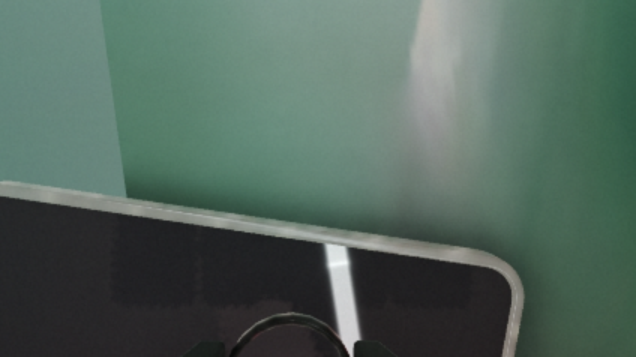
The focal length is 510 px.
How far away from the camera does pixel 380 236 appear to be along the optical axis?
0.148 metres

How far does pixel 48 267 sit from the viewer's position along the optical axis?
0.138m

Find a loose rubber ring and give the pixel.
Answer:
(317, 327)

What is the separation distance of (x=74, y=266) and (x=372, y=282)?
0.083 meters

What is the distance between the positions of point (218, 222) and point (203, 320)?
0.091ft

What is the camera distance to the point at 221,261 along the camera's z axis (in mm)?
140

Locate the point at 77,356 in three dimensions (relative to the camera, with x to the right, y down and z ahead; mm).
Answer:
(-67, 50, 140)

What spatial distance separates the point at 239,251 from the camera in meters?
0.140

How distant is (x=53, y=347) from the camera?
14.0 centimetres

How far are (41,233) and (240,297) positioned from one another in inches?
2.27

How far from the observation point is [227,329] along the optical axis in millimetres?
141

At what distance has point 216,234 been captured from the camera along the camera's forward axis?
14.0cm

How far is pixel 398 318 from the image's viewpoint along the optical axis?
14.3 centimetres

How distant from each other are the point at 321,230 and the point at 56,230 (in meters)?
0.073

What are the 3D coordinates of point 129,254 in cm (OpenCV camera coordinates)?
(-5.2, 2.1, 13.9)
